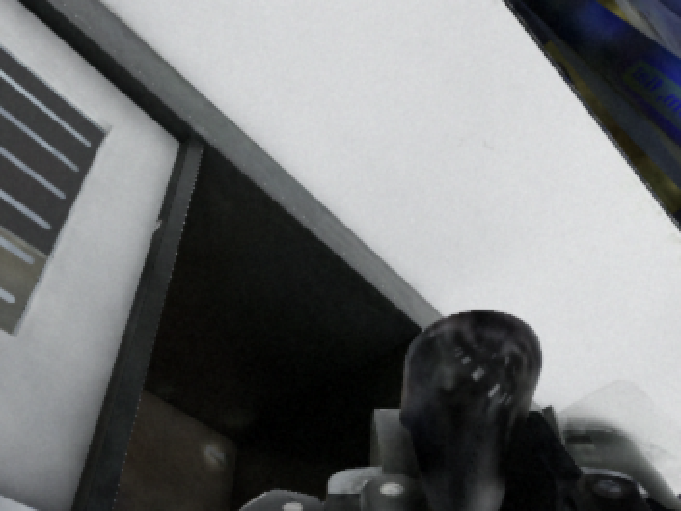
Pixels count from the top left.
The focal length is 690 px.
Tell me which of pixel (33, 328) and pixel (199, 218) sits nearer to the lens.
pixel (33, 328)
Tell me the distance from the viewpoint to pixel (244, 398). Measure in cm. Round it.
75 centimetres
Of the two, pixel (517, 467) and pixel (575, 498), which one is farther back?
pixel (517, 467)
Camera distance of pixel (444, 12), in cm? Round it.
58 centimetres
